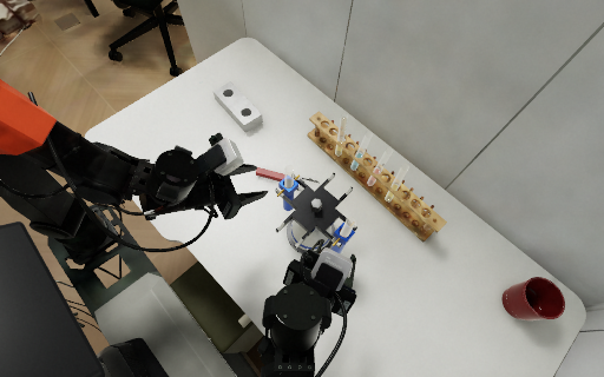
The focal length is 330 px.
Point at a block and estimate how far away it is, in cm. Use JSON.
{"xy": [247, 121], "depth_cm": 89.4}
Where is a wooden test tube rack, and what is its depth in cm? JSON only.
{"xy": [411, 215], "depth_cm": 81.7}
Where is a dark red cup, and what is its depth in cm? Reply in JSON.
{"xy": [534, 306], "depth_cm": 73.4}
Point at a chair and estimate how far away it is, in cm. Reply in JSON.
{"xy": [153, 7], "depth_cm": 159.6}
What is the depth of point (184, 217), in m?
0.806
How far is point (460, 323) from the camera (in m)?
0.724
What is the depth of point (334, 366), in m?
0.677
